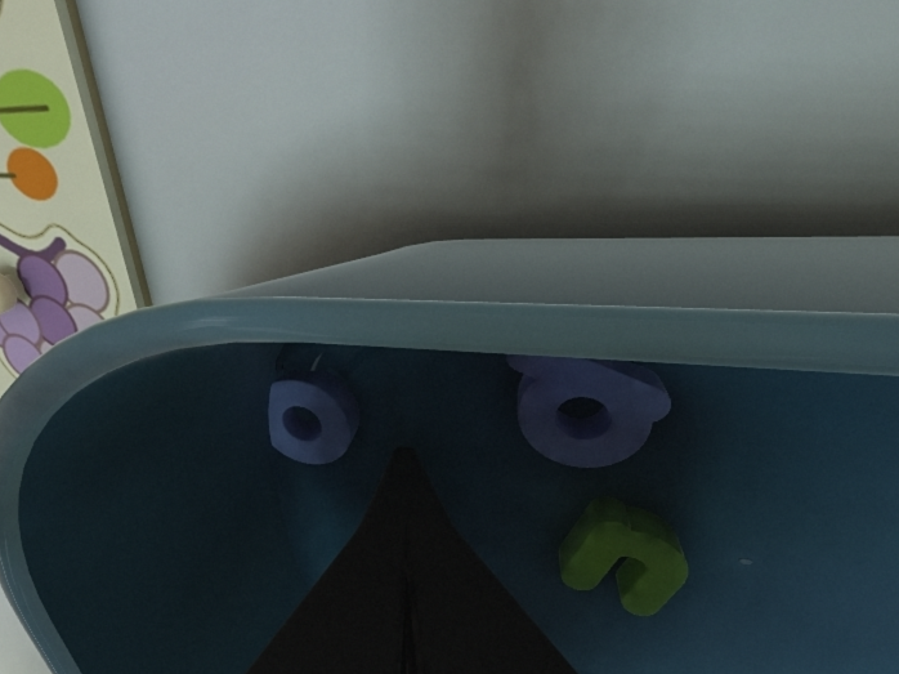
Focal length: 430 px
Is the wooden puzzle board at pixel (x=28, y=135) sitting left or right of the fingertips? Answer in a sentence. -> For alignment with the wooden puzzle board at pixel (x=28, y=135), the direction of travel is left.
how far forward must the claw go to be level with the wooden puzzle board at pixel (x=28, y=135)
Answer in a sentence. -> Counting only the direction the gripper points, the wooden puzzle board at pixel (x=28, y=135) is ahead of the jaw tips by 2.5 cm.
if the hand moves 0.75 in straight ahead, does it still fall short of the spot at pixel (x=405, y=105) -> no
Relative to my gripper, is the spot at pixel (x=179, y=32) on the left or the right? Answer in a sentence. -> The spot at pixel (x=179, y=32) is positioned to the gripper's left.
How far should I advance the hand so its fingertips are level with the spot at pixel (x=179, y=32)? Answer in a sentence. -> Depth-wise, along the approach, the spot at pixel (x=179, y=32) lies in front of the fingers by 2.0 cm.
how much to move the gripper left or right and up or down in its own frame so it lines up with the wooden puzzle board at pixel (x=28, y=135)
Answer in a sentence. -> The in-plane displacement from the gripper axis to the wooden puzzle board at pixel (x=28, y=135) amounts to 8.5 cm to the left and 7.5 cm up.
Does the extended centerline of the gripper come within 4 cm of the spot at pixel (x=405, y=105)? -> no
